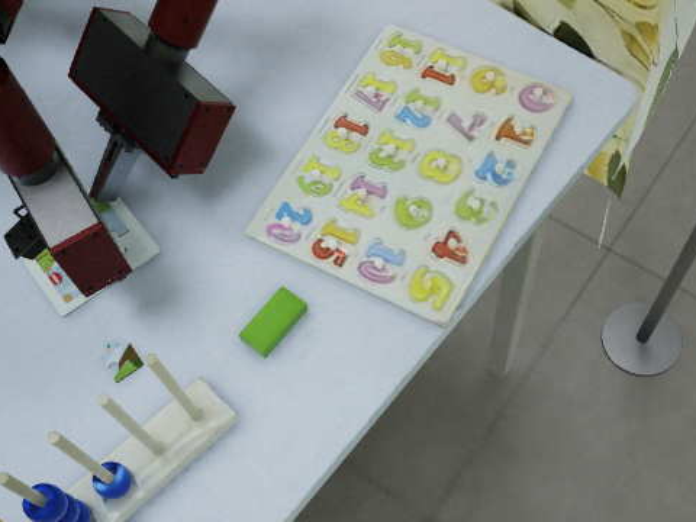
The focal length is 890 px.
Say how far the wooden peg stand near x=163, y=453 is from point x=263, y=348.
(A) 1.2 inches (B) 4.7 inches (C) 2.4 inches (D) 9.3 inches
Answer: (B) 4.7 inches
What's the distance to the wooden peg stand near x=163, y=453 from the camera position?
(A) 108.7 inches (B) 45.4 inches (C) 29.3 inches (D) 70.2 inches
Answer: (C) 29.3 inches
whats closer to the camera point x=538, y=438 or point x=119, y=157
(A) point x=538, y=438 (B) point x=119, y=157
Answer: (B) point x=119, y=157
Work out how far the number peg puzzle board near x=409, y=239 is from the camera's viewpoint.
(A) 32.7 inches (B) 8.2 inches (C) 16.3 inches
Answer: (A) 32.7 inches
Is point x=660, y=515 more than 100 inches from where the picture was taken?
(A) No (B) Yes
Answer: (A) No
